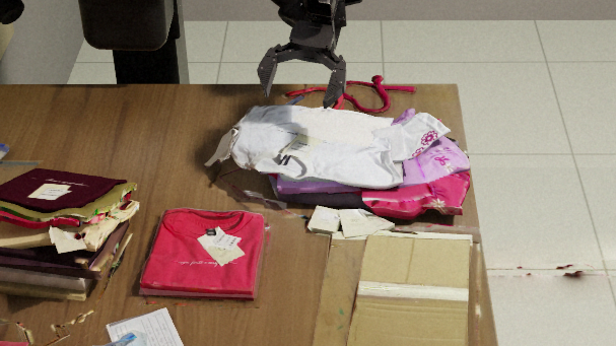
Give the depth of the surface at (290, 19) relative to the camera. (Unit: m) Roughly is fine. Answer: 2.5
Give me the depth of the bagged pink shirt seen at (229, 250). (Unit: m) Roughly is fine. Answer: 2.0
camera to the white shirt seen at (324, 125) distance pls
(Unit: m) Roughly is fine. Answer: 2.2
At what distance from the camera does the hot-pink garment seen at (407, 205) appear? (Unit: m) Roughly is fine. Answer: 2.1
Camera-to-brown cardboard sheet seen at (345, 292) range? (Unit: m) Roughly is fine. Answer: 1.9
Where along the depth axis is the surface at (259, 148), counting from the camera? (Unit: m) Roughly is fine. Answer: 2.2
